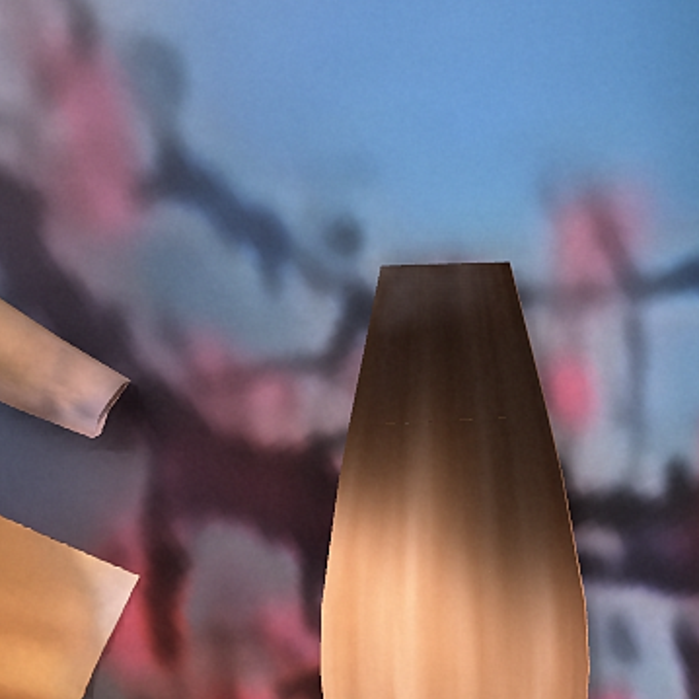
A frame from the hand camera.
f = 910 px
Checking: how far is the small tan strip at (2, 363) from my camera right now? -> roughly 108 mm
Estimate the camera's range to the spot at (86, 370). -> roughly 109 mm
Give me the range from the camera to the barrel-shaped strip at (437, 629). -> roughly 108 mm
